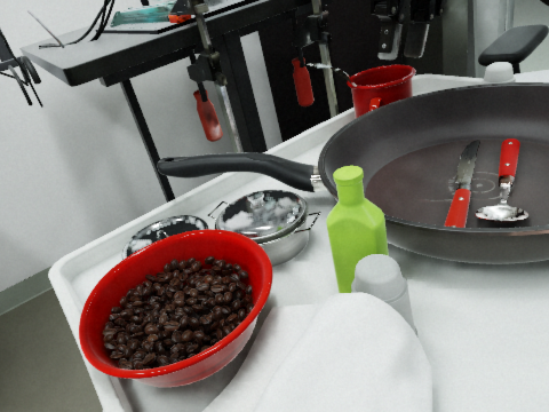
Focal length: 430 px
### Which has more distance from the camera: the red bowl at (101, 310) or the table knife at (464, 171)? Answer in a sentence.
The table knife is the more distant one.

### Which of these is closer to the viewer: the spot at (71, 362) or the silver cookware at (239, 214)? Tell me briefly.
Should be the silver cookware at (239, 214).

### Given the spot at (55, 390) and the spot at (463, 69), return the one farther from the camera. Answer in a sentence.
It's the spot at (463, 69).

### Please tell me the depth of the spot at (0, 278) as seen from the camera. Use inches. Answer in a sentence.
I'd estimate 65.5 in.

